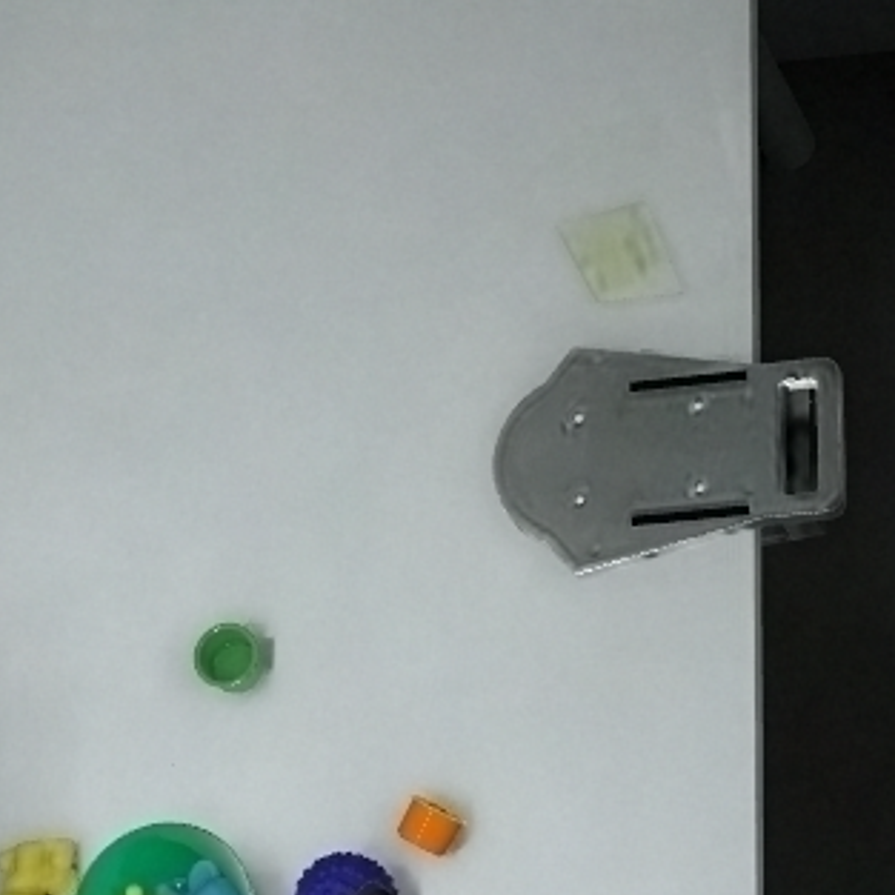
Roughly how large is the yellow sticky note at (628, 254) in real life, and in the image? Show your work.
True span ≈ 6.9 cm
Edges: (581, 274), (660, 241)
Span in the image = √((660 − 581)² + (274 − 241)²) = 86 px
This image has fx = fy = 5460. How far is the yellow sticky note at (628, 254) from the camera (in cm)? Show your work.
Depth = focal length × true span ÷ span in the image = 5460 × 6.9 ÷ 86 = 438.1 cm
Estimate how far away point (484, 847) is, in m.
4.33
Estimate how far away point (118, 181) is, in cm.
460.8
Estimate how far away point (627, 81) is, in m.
4.48
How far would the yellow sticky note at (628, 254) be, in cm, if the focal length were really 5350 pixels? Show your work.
Depth = focal length × true span ÷ span in the image = 5350 × 6.9 ÷ 86 = 429.2 cm
